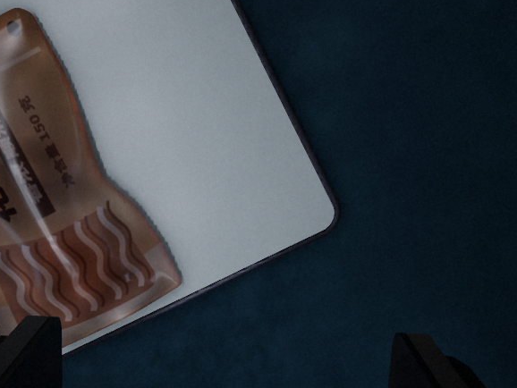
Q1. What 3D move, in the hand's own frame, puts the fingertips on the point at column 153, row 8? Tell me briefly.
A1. Move the gripper 0.044 m to the left, 0.100 m up and 0.221 m forward.

